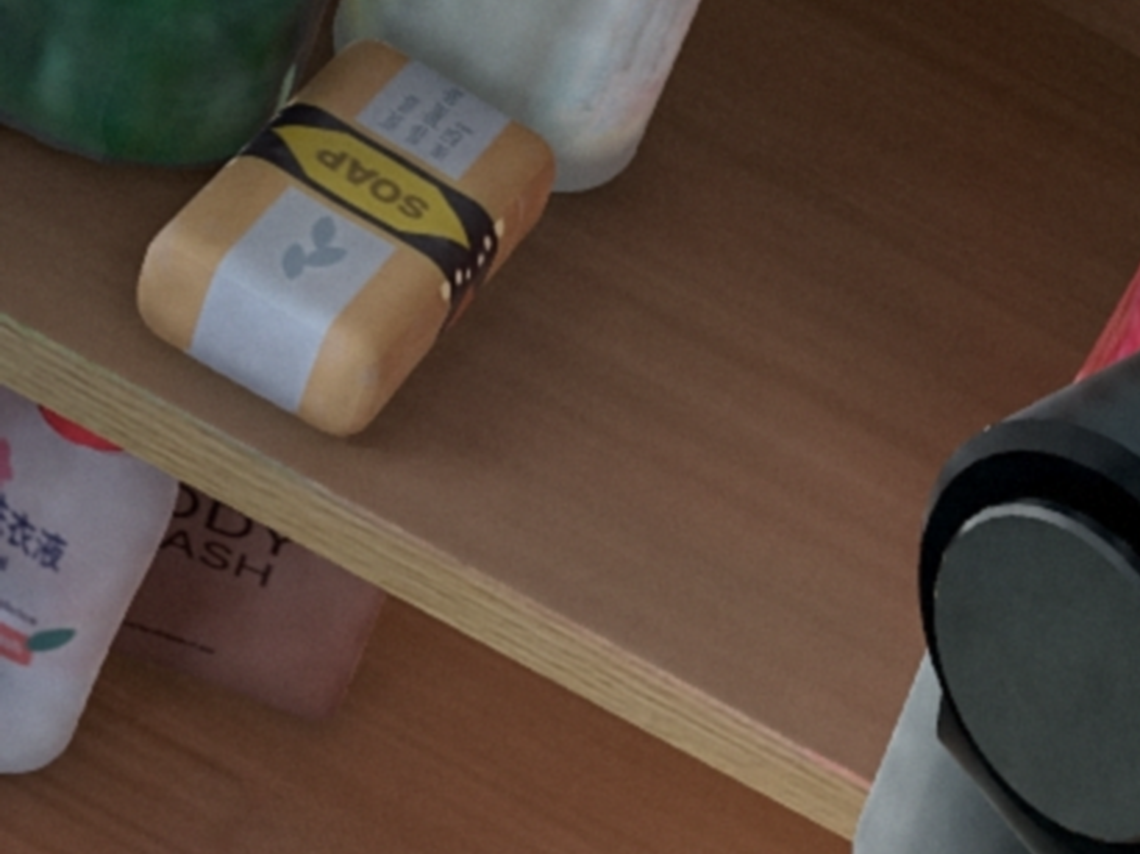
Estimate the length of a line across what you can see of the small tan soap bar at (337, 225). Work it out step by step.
Actual size ≈ 5.5 cm
Endpoints: (244, 147), (453, 323)
Size in the image = √((453 - 244)² + (323 - 147)²) = 273 px
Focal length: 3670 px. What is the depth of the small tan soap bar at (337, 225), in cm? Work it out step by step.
Distance from the camera = focal length · actual size / size in the image = 3670 · 5.5 / 273 = 73.9 cm
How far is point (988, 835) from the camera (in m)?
0.552
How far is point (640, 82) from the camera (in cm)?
80.2
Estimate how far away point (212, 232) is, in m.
0.730
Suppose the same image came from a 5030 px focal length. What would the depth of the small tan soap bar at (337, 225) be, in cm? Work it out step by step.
Distance from the camera = focal length · actual size / size in the image = 5030 · 5.5 / 273 = 101.3 cm
